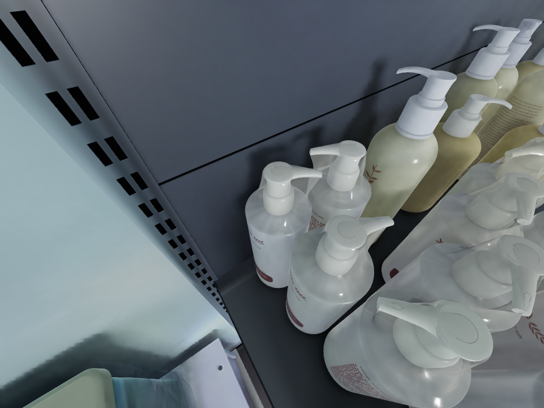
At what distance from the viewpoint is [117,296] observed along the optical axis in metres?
0.33

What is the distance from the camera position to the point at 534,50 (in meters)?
0.45

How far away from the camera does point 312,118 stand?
0.20 meters

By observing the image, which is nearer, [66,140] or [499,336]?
[66,140]

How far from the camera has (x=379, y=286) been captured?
27.0 cm

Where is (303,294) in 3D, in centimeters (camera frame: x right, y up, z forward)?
(2.3, -6.4, 15.1)

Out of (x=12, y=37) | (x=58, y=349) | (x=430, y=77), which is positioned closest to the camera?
(x=12, y=37)

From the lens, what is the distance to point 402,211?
1.128 ft

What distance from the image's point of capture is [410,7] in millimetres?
174

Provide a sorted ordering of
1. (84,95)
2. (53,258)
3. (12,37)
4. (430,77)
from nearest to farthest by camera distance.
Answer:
1. (12,37)
2. (84,95)
3. (430,77)
4. (53,258)

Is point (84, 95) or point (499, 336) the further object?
point (499, 336)

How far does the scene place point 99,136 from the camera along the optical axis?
0.354 ft

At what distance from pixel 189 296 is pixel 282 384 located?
0.32 metres

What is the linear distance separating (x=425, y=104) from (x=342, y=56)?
2.94 inches

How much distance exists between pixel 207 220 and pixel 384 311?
15.5cm

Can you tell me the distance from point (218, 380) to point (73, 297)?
52.4 centimetres

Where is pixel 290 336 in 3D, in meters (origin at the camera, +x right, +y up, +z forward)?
(0.021, -0.149, 0.238)

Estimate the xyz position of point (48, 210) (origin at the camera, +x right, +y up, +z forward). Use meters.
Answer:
(-0.210, -0.006, 0.199)

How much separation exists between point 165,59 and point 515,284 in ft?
0.67

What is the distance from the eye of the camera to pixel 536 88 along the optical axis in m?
0.27

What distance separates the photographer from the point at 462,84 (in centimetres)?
26.2

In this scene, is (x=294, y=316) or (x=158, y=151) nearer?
(x=158, y=151)

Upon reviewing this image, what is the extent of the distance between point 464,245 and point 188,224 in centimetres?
22.6
